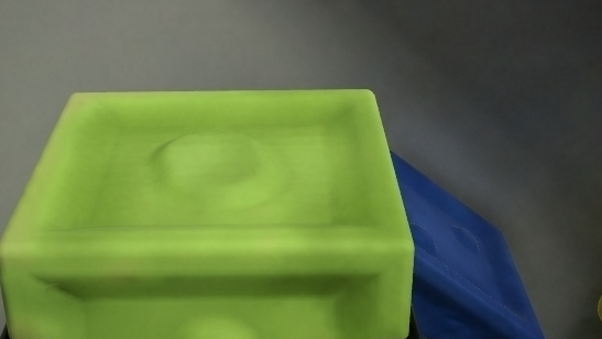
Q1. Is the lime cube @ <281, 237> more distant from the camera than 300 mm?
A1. no

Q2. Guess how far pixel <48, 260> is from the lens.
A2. 120 mm

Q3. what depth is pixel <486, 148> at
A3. 268 mm

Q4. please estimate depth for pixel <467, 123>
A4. 265 mm

